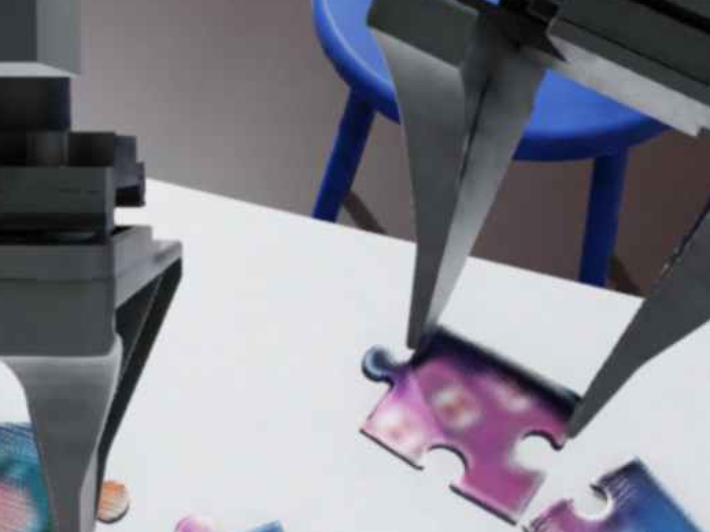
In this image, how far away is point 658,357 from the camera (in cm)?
38.2

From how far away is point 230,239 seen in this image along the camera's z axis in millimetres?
398

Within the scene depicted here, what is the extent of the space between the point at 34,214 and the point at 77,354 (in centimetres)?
2.3

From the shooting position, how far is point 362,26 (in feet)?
2.940

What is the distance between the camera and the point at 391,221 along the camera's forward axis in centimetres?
138.3

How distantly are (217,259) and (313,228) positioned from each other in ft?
0.114

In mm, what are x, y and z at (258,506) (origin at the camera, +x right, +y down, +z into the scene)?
(-28, 68, 340)

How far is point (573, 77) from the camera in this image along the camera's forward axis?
0.981ft

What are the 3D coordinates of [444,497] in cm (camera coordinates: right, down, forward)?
(2.5, 6.6, 34.7)

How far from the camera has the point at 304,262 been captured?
0.394 metres

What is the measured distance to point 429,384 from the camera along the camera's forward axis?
31.3 centimetres

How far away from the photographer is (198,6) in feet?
5.194

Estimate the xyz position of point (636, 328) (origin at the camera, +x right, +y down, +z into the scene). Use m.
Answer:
(0.061, 0.014, 0.267)

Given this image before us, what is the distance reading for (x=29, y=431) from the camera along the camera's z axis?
0.304m
